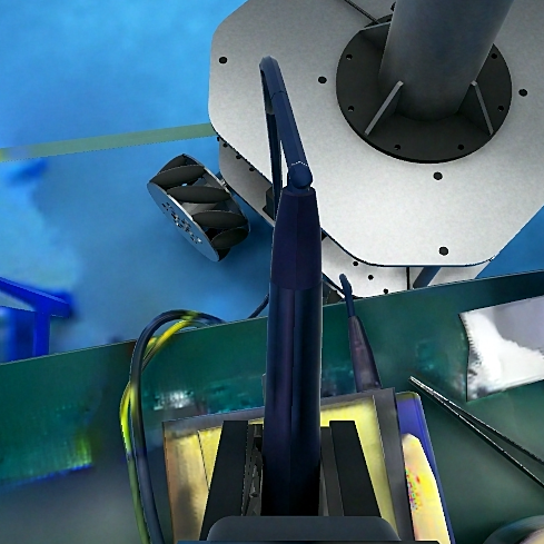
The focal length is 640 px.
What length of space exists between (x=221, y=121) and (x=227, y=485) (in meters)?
0.807

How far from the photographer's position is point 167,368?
0.369 meters

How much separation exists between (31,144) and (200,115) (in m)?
0.337

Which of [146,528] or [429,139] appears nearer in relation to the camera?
[146,528]

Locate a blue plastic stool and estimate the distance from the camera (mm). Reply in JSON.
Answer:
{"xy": [23, 296], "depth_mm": 986}

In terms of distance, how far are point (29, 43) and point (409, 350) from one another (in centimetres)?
124.0

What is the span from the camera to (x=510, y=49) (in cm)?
93.1

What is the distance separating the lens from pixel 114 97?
128.5 centimetres

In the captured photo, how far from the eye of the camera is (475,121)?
0.875m

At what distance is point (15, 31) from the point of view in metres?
1.339

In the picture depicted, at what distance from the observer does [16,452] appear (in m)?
0.356

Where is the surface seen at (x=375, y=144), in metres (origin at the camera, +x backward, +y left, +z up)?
(-0.874, -0.143, 0.176)

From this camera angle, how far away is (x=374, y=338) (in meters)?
0.373

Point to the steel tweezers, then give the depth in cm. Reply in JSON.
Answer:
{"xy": [438, 398], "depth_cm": 35.8}

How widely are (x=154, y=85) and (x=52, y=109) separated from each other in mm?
208

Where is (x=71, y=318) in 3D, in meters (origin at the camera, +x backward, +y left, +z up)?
(-1.142, 0.359, -0.084)

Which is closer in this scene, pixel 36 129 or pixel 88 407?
pixel 88 407

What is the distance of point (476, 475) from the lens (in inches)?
13.70

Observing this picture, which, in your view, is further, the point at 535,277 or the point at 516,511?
the point at 535,277

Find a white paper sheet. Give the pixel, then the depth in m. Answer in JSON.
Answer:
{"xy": [510, 363], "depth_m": 0.365}

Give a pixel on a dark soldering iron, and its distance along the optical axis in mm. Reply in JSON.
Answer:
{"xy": [292, 369], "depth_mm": 134}
